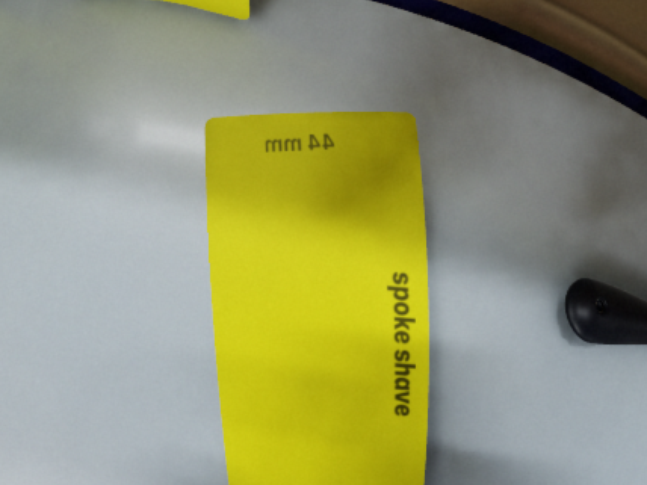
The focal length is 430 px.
est. distance the yellow card @ [310, 222] to the surface at [520, 130] = 3.6 in
estimated 3D distance, the surface at [532, 384] to the surface at [142, 160] = 6.8 in
the yellow card @ [310, 222] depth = 5.7 in
the surface at [520, 130] observed depth = 6.1 in
